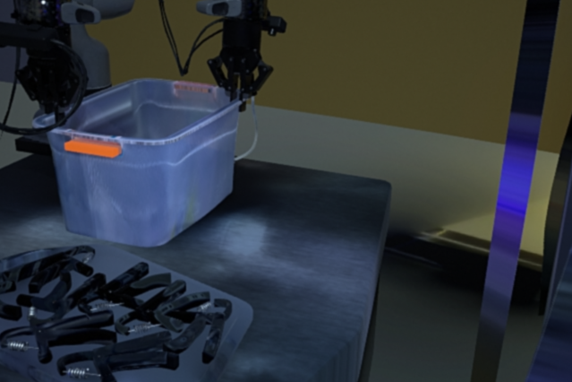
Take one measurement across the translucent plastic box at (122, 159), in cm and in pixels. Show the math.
Physical span ≈ 36.2 cm
Edge pixels: (52, 152), (233, 171)
Apparent span = √((233 - 52)² + (171 - 152)²) = 182 px
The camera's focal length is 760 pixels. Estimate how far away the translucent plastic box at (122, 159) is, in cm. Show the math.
Distance = focal length × physical span / apparent span = 760 × 36.2 / 182 = 151.2 cm
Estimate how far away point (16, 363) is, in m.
0.994
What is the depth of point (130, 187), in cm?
130.6
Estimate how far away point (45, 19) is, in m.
1.256
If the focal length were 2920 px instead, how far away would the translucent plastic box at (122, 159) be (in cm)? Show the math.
Distance = focal length × physical span / apparent span = 2920 × 36.2 / 182 = 580.8 cm
